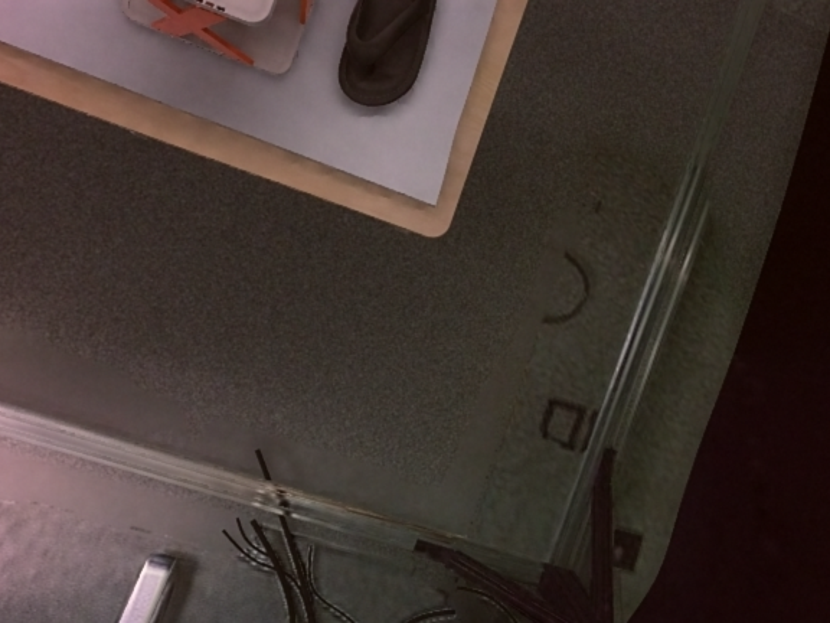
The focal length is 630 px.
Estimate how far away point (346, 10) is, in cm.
94.9
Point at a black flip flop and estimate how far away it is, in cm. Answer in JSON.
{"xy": [389, 68], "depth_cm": 94.2}
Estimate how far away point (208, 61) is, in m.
0.914
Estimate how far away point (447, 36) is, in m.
0.975
